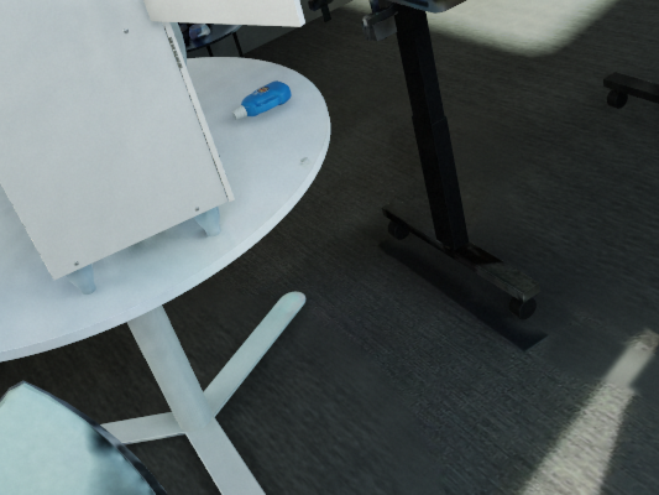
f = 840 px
Q: What's the distance to the surface at (124, 74) from the camera position?
A: Roughly 1.114 m.
Q: What's the camera depth reading for the surface at (205, 187)?
A: That's 1.240 m.
Q: What's the z-distance of the surface at (106, 215) from the camera?
A: The depth is 1.194 m.
